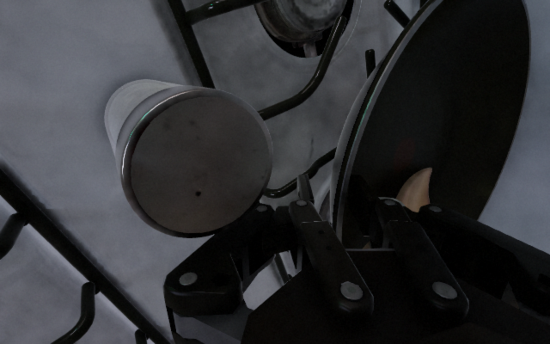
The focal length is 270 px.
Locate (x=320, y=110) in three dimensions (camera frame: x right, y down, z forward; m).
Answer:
(0.043, -0.057, 0.248)

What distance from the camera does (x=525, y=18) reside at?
20.7cm

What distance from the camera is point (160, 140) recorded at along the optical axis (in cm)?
6.7

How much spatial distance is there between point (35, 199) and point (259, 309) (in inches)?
5.14

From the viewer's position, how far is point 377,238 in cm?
13.0

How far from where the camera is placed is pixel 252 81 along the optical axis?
7.92 inches

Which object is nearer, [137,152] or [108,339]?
[137,152]

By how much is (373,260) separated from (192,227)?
0.206 feet

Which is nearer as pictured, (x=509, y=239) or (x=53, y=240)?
(x=509, y=239)

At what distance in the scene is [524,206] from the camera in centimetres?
36.2

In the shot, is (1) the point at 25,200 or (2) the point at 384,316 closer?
(2) the point at 384,316

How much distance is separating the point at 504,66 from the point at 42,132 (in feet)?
1.151

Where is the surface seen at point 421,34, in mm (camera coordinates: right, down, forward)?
(105, -98, 191)

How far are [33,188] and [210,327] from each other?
118 millimetres

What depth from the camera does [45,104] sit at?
12.2 cm

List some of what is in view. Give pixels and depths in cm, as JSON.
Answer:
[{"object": "stove grate", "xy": [220, 9], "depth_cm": 12.5}]

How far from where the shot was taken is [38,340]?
174 millimetres

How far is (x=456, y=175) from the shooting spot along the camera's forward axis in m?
0.303
